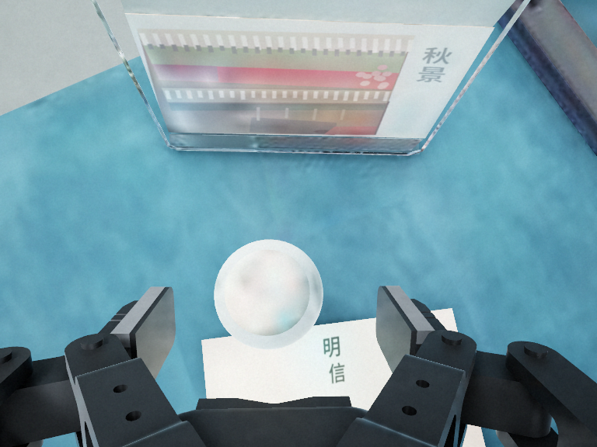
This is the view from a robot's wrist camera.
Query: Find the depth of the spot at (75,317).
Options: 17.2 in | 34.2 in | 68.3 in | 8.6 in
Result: 8.6 in
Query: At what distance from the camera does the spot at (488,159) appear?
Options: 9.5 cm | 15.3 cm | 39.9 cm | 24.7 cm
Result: 24.7 cm
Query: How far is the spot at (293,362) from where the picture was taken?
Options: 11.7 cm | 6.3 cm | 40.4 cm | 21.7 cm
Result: 21.7 cm
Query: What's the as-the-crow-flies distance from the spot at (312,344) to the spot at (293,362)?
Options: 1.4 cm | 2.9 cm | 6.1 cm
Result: 1.4 cm
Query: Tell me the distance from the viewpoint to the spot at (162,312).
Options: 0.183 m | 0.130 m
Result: 0.130 m
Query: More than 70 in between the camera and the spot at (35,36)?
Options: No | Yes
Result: No
